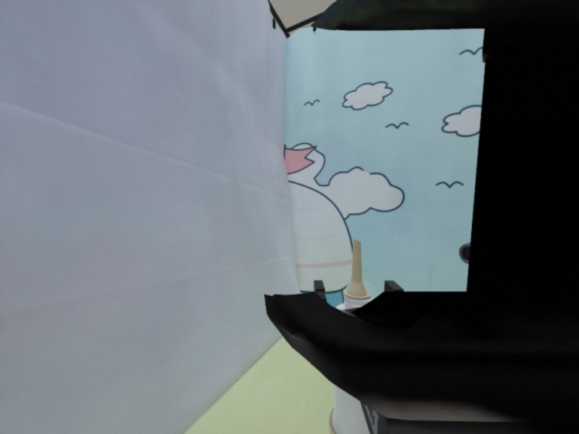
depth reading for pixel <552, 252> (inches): 0.5
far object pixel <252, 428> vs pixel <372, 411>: pixel <252, 428>
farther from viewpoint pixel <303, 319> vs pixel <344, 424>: pixel <344, 424>
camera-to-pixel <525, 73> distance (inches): 0.5
